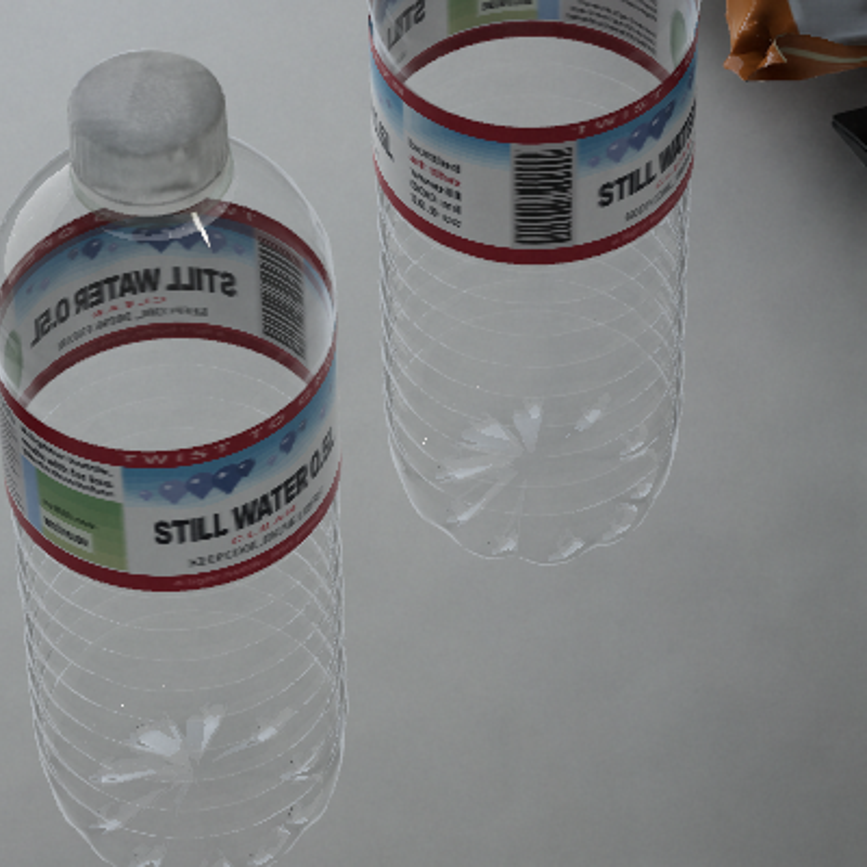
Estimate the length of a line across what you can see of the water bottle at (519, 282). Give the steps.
Physical size ≈ 6.2 cm
Endpoints: (379, 282), (687, 282)
Apparent size = 687 − 379 = 308 px
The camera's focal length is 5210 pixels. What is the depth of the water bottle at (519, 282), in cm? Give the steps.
Depth = focal length × physical size ÷ apparent size = 5210 × 6.2 ÷ 308 = 104.9 cm
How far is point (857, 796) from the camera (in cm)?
105.8
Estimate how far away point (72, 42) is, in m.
1.214
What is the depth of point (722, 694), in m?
1.077
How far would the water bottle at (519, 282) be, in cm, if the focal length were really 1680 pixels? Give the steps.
Depth = focal length × physical size ÷ apparent size = 1680 × 6.2 ÷ 308 = 33.8 cm
